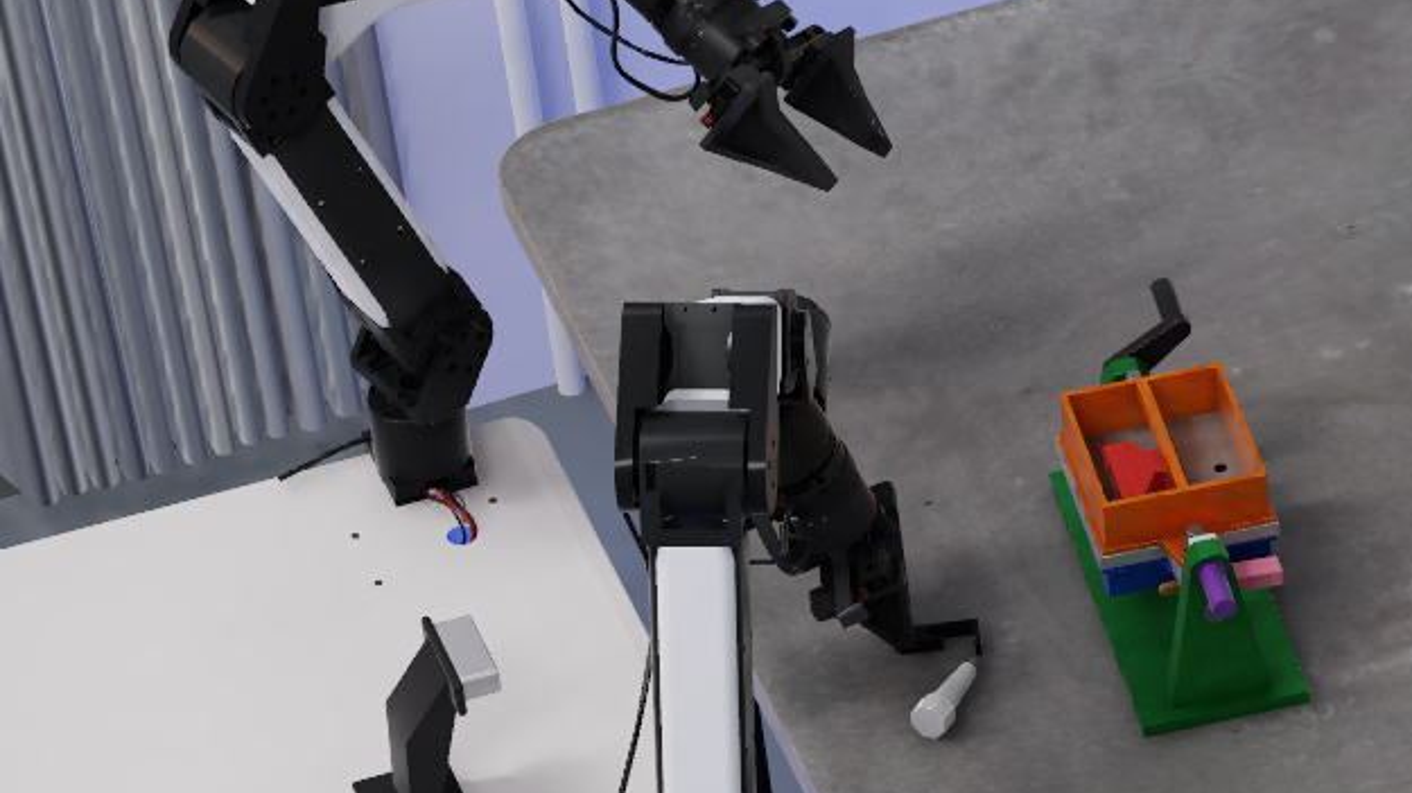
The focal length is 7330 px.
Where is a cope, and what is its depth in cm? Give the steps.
Location: (1189, 389)
Edges: (1080, 496), (1248, 433)
Size in pixels = sqrt((1248 - 1080)**2 + (496 - 433)**2) = 179 px
Real size ~ 11.0 cm
Distance from the camera = focal length * real size / size in pixels = 7330 * 11.0 / 179 = 450.4 cm
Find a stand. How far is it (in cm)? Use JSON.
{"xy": [1171, 690], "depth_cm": 442.6}
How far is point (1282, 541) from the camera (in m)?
4.55
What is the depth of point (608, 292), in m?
4.79
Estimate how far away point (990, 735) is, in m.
4.44
